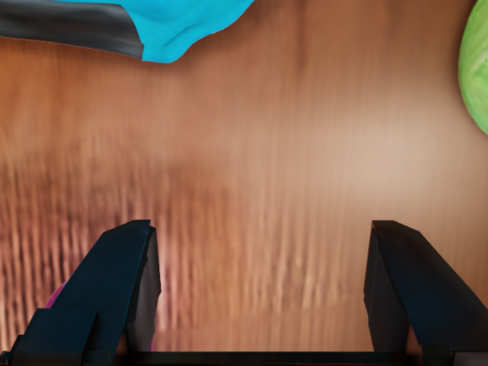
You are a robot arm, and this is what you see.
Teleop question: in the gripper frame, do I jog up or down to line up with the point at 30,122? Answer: up
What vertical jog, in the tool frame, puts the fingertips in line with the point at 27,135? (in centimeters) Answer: 1.1 cm up
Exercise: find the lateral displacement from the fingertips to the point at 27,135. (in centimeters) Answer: 7.5 cm to the left
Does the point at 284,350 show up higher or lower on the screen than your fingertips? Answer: lower
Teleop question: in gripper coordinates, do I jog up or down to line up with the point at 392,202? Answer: down
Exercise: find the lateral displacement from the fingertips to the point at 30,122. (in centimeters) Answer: 7.4 cm to the left
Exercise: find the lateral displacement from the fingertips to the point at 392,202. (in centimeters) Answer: 5.2 cm to the right
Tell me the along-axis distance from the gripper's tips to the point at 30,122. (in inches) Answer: 2.1 in
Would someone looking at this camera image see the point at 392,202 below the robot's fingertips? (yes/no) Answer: no
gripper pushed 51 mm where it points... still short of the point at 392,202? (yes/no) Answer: yes
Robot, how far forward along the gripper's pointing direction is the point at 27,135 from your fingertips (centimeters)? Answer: 5.3 cm
